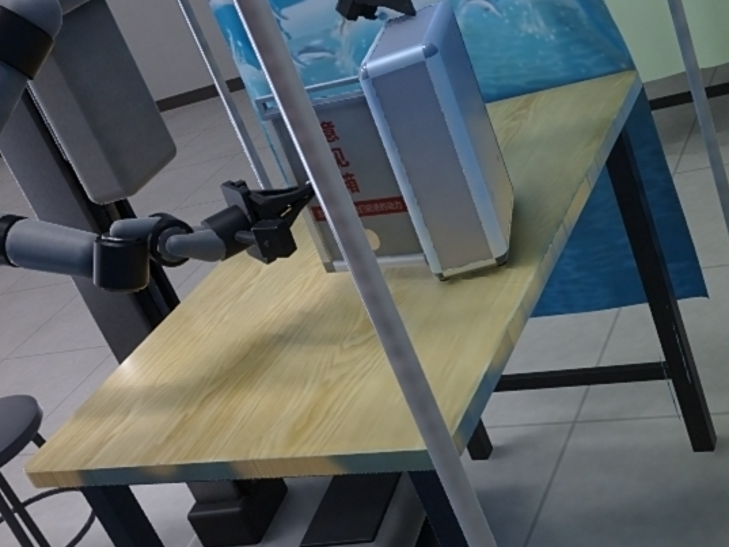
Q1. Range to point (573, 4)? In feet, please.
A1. 5.8

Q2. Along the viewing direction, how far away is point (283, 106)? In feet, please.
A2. 2.4

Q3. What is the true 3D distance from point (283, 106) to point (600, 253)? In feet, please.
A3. 4.3

